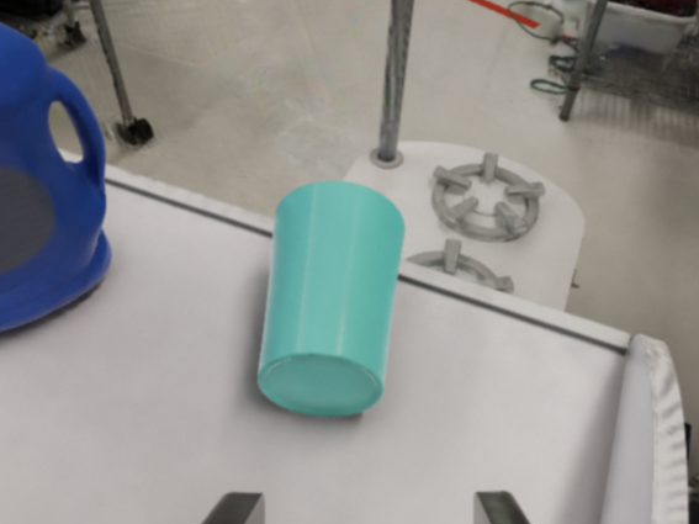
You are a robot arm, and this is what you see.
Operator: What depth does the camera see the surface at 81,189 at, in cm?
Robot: about 25.1 cm
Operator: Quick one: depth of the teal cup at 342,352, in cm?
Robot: about 21.2 cm
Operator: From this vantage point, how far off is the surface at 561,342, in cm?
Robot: about 26.7 cm
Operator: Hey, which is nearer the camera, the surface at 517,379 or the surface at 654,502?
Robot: the surface at 654,502
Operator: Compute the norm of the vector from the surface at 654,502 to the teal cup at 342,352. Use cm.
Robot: about 9.2 cm
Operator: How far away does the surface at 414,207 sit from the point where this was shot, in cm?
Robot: about 86.9 cm
